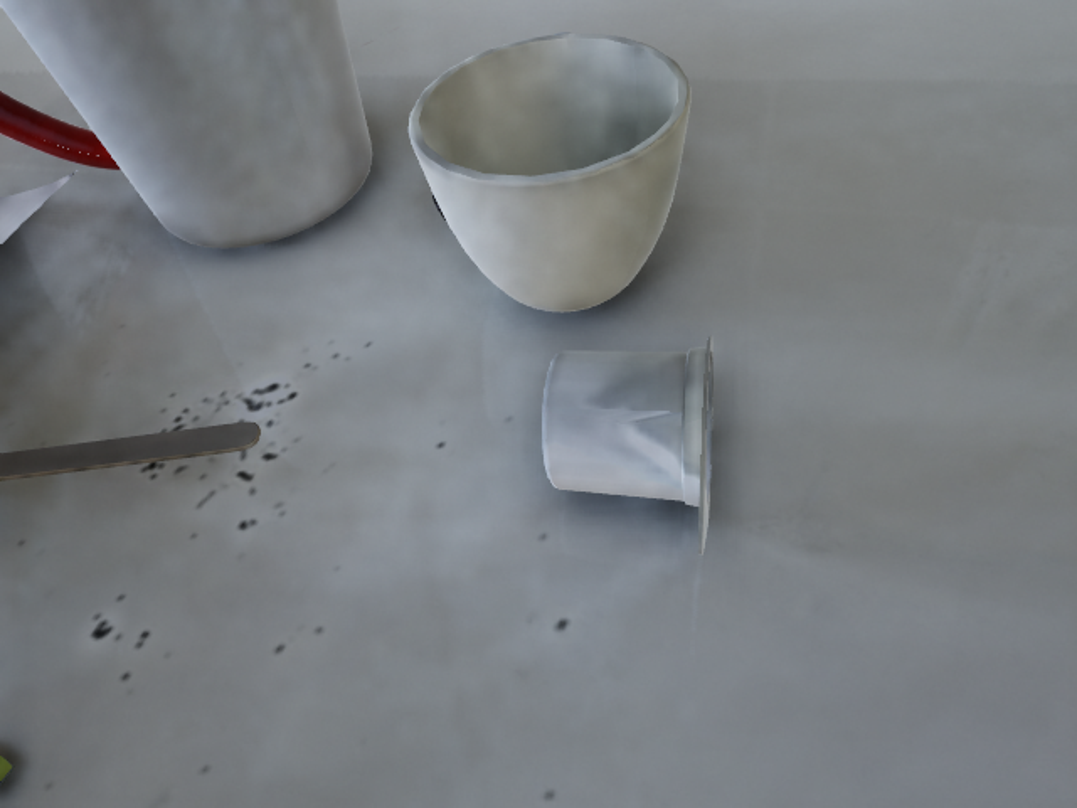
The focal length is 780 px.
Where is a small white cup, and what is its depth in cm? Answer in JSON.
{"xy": [574, 137], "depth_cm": 20.9}
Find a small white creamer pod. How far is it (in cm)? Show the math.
Location: (663, 394)
Edges: (541, 445), (711, 445)
Apparent size = 711 - 541 = 170 px
Physical size: about 3.2 cm
Depth = focal length * physical size / apparent size = 780 * 3.2 / 170 = 14.7 cm
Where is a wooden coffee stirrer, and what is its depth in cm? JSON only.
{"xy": [170, 443], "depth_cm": 13.0}
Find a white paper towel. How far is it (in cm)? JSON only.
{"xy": [12, 217], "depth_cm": 24.7}
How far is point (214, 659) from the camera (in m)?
0.152
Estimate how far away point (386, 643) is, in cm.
15.0
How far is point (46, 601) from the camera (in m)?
0.165
